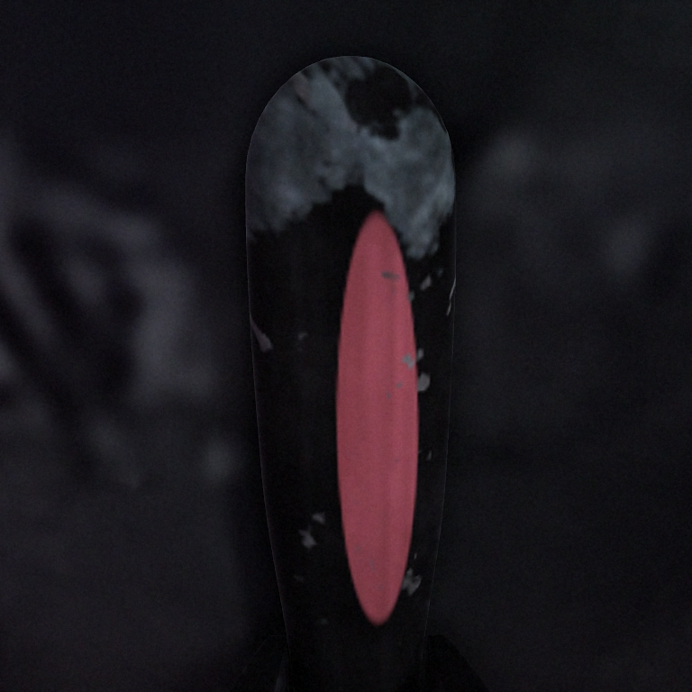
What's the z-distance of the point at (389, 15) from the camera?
9.4 cm.
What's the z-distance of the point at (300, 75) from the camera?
8.0 cm.
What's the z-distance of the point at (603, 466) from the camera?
10.3 cm.
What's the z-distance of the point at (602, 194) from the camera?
9.7 cm.
